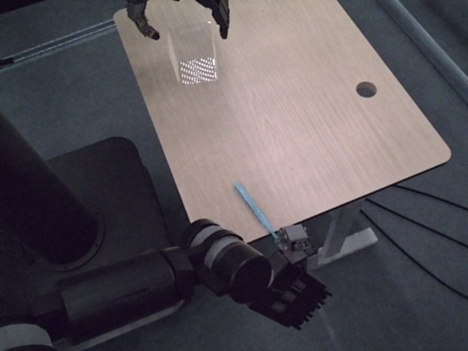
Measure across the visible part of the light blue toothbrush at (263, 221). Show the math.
True size ~ 18.4 cm
Edges: (235, 184), (285, 249)
Size in pixels = sqrt((285 - 235)**2 + (249 - 184)**2) = 82 px
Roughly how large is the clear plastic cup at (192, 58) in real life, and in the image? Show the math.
True size ~ 14.1 cm
Edges: (188, 24), (196, 82)
Size in pixels = sqrt((196 - 188)**2 + (82 - 24)**2) = 59 px
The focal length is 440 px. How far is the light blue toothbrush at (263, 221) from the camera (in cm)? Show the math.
Distance = focal length * true size / size in pixels = 440 * 18.4 / 82 = 98.7 cm
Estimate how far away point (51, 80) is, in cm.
200.3
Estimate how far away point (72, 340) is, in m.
0.48
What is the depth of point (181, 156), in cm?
103.6
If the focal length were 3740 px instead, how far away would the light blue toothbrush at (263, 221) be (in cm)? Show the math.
Distance = focal length * true size / size in pixels = 3740 * 18.4 / 82 = 839.2 cm
